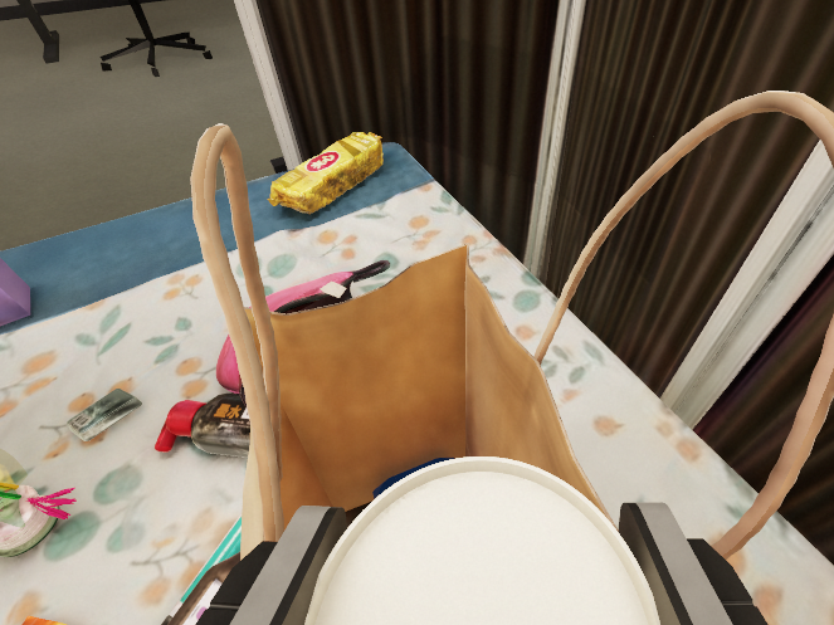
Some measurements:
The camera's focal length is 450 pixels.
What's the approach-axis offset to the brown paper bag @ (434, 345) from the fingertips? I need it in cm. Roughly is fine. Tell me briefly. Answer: Approx. 17 centimeters.
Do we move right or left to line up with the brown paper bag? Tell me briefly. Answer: Looks like left.
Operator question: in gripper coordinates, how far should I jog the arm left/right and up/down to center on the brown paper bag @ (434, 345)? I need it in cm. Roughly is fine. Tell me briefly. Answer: It's 3 centimeters to the left and 4 centimeters down.
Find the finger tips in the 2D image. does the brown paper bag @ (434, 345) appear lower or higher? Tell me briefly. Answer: The brown paper bag @ (434, 345) is higher in the 2D image.
